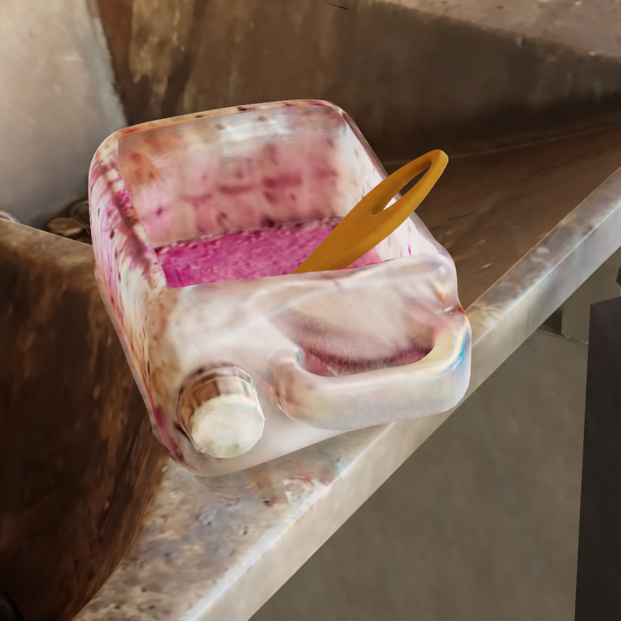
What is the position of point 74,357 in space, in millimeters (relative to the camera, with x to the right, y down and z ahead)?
(-162, 32, 1447)

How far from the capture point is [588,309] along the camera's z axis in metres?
1.864

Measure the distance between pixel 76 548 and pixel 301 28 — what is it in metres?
0.636

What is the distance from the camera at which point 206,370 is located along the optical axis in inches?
46.34

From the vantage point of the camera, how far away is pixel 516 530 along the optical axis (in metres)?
2.040

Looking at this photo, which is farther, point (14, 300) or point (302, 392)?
point (14, 300)

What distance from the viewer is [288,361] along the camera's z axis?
3.912 feet

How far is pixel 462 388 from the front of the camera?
1214mm

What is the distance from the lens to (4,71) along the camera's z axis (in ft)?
6.211

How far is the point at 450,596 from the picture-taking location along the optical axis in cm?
213.4

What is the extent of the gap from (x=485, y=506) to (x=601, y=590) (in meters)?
0.558

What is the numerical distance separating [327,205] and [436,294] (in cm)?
22.9

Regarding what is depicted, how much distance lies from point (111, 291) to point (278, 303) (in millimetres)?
153

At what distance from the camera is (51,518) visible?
1.453 meters

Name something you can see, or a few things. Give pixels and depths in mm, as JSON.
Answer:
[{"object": "yellow handled paintbrush", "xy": [346, 236], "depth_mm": 1262}]

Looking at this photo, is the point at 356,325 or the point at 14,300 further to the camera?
the point at 14,300

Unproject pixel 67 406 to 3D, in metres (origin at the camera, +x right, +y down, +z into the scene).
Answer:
(-0.167, 0.066, 1.453)

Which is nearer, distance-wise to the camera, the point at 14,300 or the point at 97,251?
the point at 97,251
